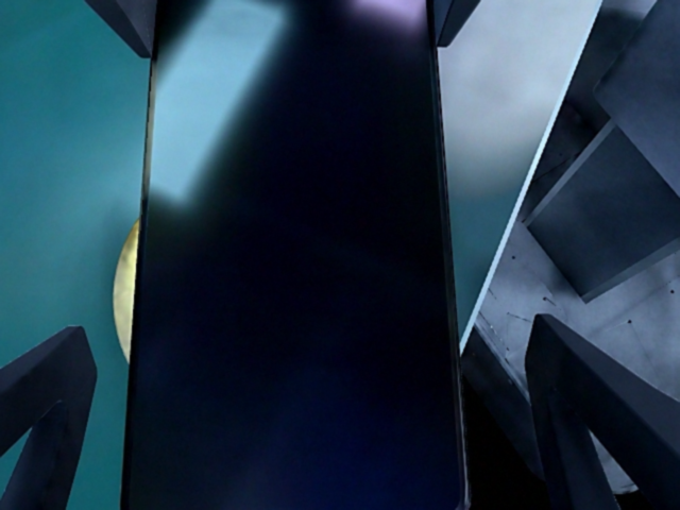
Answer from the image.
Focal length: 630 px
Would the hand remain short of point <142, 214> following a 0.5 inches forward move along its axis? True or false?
True.
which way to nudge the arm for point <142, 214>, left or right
Point <142, 214>? left.
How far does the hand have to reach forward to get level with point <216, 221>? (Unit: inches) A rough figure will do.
1 inch from the fingertips.
